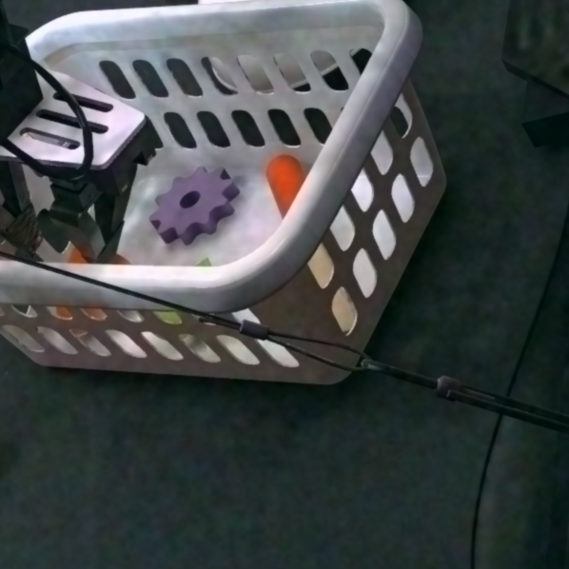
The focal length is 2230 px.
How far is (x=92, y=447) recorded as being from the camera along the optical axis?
46.58 inches

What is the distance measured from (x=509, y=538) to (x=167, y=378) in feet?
0.841

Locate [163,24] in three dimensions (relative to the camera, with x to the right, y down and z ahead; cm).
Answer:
(-6.6, -14.2, 121.8)

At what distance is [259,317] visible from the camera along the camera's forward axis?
3.542 feet

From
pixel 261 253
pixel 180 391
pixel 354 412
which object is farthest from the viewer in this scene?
pixel 180 391

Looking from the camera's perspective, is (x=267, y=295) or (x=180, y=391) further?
(x=180, y=391)

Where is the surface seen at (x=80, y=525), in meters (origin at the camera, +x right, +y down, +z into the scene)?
(-0.105, 0.124, 1.146)

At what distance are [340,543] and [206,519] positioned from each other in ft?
0.278

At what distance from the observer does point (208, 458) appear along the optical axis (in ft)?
3.723

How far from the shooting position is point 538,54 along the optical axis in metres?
1.178

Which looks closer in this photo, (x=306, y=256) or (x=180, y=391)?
(x=306, y=256)

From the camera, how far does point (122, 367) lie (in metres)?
1.200

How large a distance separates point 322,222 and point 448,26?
27.9cm

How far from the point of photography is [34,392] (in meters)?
1.238

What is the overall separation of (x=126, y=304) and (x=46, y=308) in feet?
0.319

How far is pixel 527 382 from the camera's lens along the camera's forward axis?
106.7 cm

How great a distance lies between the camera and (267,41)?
1184mm
